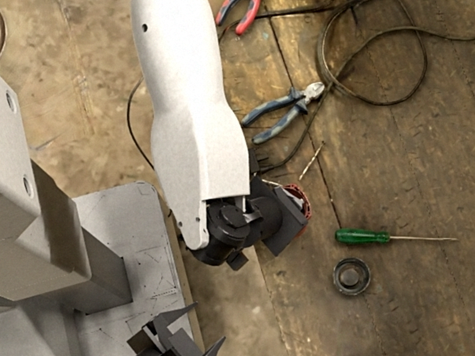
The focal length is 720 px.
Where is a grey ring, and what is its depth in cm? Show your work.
Pixel: (343, 261)
Opposite edges: (332, 276), (370, 276)
Size in the image = 370 − 332 = 38 px
True size ≈ 6.3 cm
Depth = focal length × true size ÷ size in the image = 720 × 6.3 ÷ 38 = 119.4 cm
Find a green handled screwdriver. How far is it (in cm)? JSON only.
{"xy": [356, 235], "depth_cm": 120.1}
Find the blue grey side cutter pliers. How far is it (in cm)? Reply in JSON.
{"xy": [296, 95], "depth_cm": 126.6}
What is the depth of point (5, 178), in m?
0.835
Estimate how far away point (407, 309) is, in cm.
119.7
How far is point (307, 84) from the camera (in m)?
1.295
